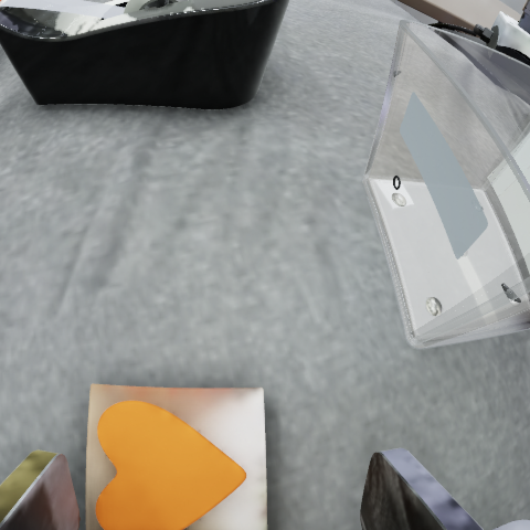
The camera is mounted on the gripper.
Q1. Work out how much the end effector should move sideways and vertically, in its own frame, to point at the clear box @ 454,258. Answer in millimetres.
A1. You'd move 63 mm right and 48 mm up.

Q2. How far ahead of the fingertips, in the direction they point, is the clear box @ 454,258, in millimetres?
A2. About 18 mm, forward only.

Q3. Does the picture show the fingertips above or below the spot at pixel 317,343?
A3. In the picture, the fingertips are below the spot at pixel 317,343.

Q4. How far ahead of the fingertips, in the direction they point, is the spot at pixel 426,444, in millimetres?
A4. About 34 mm, forward only.

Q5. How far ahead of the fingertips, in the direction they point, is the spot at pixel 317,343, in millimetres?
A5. About 53 mm, forward only.

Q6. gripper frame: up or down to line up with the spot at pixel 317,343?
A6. The gripper should go up.

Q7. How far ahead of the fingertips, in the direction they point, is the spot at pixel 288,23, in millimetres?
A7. About 177 mm, forward only.

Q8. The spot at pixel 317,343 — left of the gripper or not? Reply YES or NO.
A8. NO

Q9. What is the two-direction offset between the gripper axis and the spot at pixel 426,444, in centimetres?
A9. The gripper should go 7.3 cm right and 1.8 cm down.

